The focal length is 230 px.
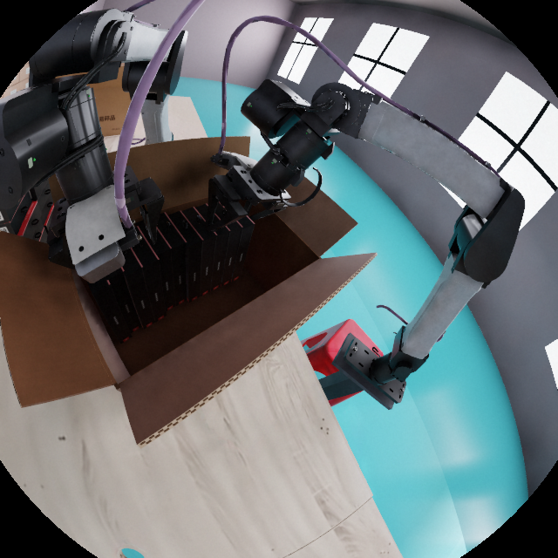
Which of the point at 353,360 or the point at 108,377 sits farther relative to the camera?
the point at 353,360

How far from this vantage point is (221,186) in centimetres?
26.9

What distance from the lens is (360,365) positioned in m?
0.47

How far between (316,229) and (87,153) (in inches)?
14.34

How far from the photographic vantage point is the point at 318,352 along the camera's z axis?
2.828ft

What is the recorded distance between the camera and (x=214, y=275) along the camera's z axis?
1.436ft

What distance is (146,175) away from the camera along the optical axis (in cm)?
27.0

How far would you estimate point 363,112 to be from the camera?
0.619 ft

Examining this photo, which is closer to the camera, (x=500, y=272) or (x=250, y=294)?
(x=500, y=272)

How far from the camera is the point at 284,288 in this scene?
0.30 metres

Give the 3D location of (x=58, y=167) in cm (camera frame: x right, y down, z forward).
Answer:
(-17.5, -8.8, 10.6)

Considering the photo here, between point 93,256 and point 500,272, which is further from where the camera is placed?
point 500,272

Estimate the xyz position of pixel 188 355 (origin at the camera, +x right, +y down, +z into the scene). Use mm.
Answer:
(-85, 72, 196)

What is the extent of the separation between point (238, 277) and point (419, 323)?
0.39 meters

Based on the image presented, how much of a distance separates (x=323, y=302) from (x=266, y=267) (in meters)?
0.30

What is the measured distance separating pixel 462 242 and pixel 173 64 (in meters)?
0.49

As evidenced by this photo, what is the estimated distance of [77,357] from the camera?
0.485ft

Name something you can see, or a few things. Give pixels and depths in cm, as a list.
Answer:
- black box (218, 255): 39.0 cm
